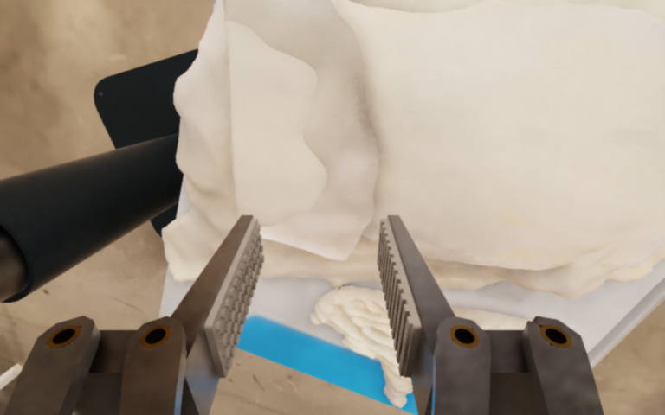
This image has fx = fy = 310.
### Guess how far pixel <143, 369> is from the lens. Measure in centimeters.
6.1

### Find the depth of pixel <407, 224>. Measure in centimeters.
24.4

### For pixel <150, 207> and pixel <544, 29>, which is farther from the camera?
pixel <150, 207>

